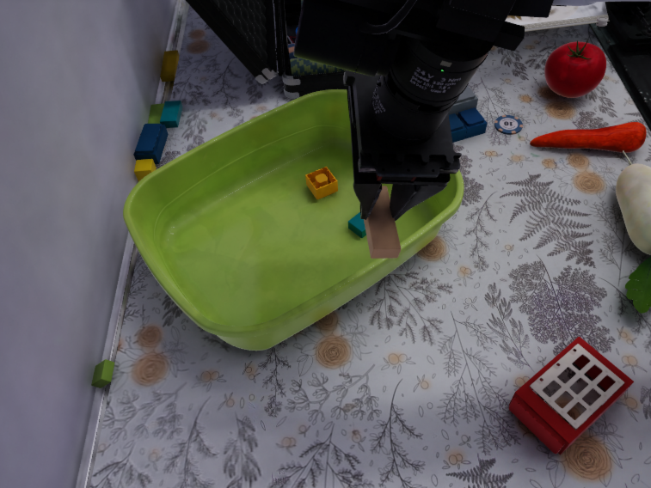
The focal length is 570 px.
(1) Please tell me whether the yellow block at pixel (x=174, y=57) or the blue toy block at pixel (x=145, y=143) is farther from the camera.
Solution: yellow block
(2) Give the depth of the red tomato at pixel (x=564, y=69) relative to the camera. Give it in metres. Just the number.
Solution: 0.812
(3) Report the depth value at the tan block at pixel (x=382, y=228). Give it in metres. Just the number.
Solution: 0.517
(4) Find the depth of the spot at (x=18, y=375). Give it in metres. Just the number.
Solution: 0.486
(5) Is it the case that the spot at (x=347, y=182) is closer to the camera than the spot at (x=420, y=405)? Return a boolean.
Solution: False
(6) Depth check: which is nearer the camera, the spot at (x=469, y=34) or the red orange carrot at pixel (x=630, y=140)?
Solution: spot at (x=469, y=34)
